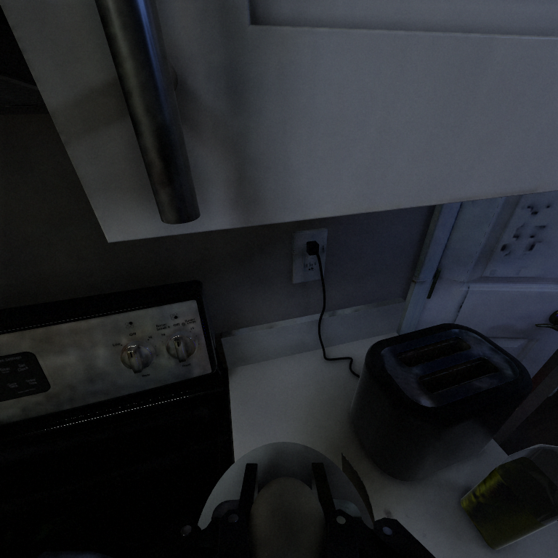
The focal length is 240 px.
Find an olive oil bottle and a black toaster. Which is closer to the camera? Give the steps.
Olive oil bottle: pixel (524, 498), depth ≈ 28.0 cm
Black toaster: pixel (411, 427), depth ≈ 32.9 cm
Comparison: 28.0 < 32.9
Closer: olive oil bottle
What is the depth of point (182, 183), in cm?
6.5
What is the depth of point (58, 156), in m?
0.339
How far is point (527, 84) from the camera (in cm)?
10.7
